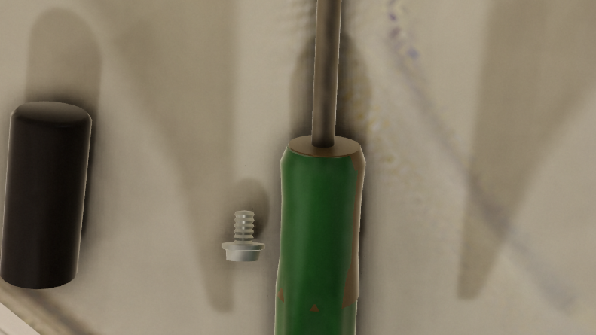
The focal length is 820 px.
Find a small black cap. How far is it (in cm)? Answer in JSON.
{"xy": [34, 153], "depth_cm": 10.2}
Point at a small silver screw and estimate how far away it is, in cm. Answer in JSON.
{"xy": [234, 253], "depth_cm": 11.1}
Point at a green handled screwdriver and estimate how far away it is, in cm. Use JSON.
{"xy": [319, 191], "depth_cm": 10.2}
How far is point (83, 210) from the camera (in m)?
0.11
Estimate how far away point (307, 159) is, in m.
0.10
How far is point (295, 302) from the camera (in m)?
0.11
